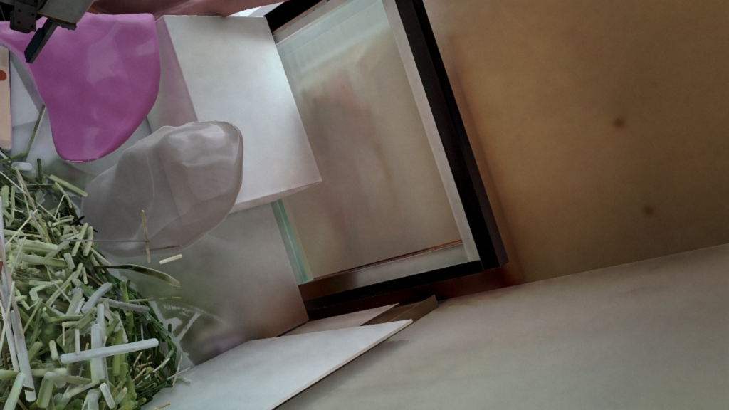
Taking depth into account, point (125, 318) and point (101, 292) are 17 centimetres apart.
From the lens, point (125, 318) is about 92 centimetres away.
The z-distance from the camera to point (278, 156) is 116 centimetres.
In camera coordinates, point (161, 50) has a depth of 108 centimetres.
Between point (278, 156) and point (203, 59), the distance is 21 centimetres.
